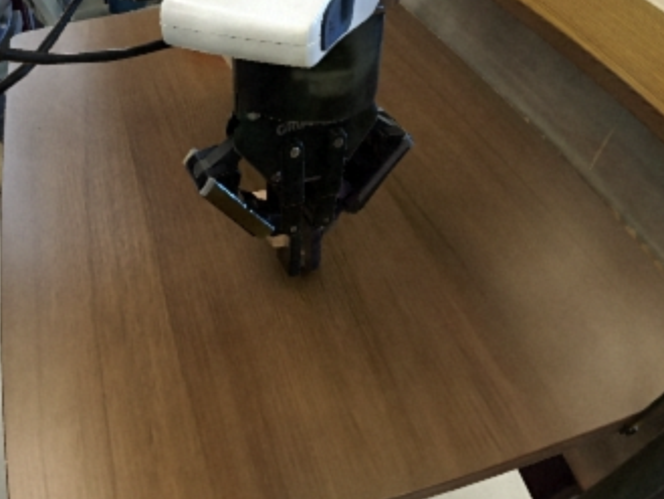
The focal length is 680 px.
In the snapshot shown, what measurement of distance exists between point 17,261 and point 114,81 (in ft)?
0.81

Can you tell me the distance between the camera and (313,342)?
1.293 ft

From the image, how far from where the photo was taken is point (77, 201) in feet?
1.56

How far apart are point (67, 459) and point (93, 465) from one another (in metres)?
0.01

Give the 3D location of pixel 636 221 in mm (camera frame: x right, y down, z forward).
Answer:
(235, -25, 490)

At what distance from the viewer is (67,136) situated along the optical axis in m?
0.54

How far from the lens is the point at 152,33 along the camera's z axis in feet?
2.27

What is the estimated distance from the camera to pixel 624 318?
42.6cm

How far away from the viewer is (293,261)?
41.6 centimetres

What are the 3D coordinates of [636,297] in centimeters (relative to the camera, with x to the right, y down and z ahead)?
(21.2, 3.0, 44.1)

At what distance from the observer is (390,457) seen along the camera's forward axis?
34.1cm

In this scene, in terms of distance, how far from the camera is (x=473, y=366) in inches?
15.30

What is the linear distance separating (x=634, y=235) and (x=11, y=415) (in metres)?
0.45

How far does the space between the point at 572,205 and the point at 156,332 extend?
32.7 centimetres

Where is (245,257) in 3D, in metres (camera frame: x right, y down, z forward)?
(-0.057, 0.005, 0.443)

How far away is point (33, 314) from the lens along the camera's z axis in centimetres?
39.4

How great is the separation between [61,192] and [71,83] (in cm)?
17.6
